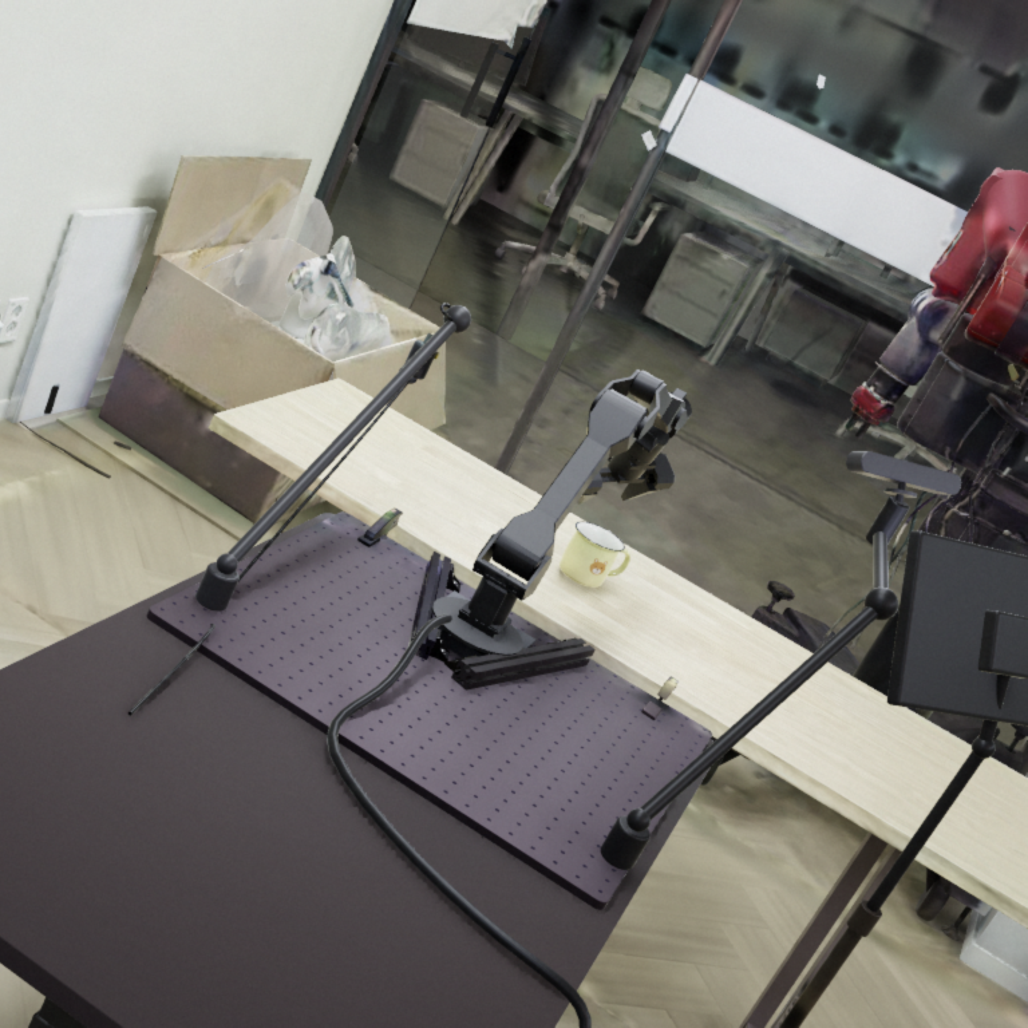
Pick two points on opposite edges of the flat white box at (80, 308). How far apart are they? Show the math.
True size ≈ 60.0 cm
Edge pixels: (41, 416), (117, 209)
Apparent size = √((117 - 41)² + (416 - 209)²) = 221 px
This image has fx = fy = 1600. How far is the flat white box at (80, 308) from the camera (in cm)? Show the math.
Distance = focal length × true size / apparent size = 1600 × 60.0 / 221 = 434.4 cm
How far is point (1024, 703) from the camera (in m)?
2.12
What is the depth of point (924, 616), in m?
2.02
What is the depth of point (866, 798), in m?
2.53
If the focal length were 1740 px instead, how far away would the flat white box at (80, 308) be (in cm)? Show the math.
Distance = focal length × true size / apparent size = 1740 × 60.0 / 221 = 472.4 cm
